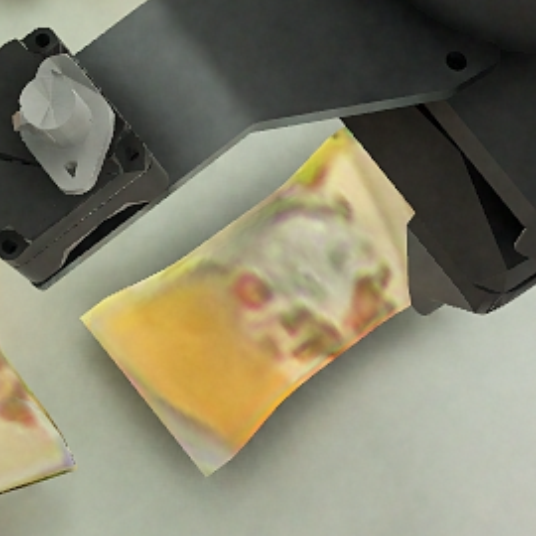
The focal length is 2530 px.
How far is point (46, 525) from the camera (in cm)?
49.5
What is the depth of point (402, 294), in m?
0.509
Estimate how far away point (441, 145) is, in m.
0.401
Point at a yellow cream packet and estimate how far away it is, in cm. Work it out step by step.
Location: (268, 284)
Opposite edges: (220, 230), (326, 365)
Size in the image = sqrt((326 - 220)^2 + (365 - 230)^2) = 172 px
Physical size: about 3.5 cm
Distance from the camera = focal length * physical size / size in the image = 2530 * 3.5 / 172 = 51.5 cm
